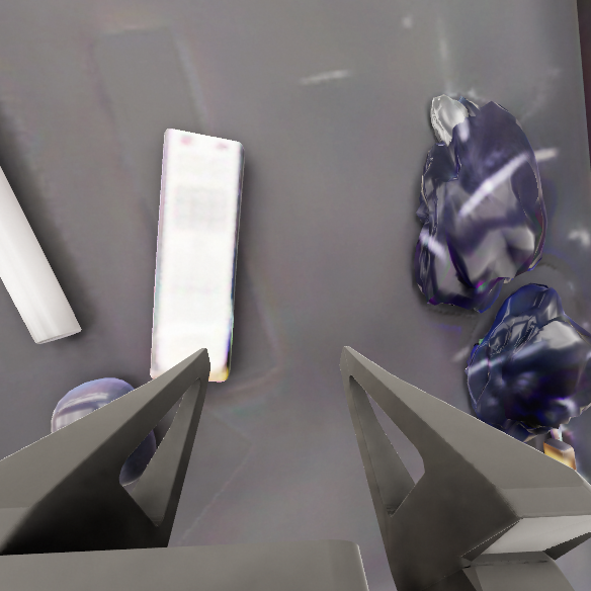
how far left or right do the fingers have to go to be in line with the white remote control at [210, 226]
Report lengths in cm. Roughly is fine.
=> 4 centimeters to the left.
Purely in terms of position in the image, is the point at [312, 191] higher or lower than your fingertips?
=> Higher.
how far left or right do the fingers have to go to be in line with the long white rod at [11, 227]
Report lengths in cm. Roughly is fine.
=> 16 centimeters to the left.
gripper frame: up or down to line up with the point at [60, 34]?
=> Up.
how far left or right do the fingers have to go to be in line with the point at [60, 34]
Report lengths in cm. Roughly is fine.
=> 14 centimeters to the left.
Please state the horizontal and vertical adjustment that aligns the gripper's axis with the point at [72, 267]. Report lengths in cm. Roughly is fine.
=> 15 centimeters to the left, 3 centimeters up.
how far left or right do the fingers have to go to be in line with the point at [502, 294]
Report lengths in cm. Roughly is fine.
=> 22 centimeters to the right.
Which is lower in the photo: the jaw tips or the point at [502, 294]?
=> The jaw tips.
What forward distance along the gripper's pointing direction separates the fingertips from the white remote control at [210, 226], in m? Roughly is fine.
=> 0.07 meters.
